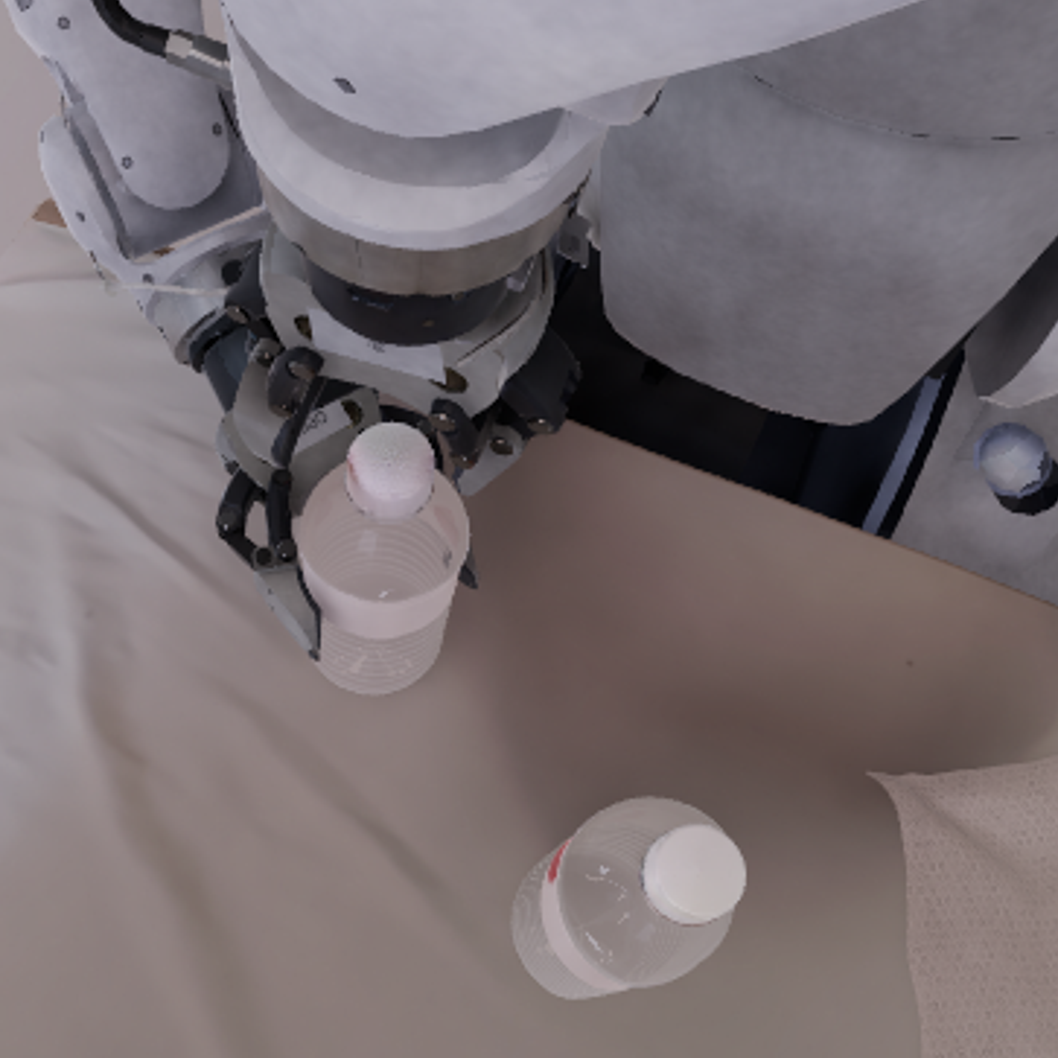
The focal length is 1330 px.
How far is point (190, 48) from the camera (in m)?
0.30
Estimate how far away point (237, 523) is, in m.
0.59
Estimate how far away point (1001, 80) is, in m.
0.43
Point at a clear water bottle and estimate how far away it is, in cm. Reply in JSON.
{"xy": [598, 951], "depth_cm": 48.0}
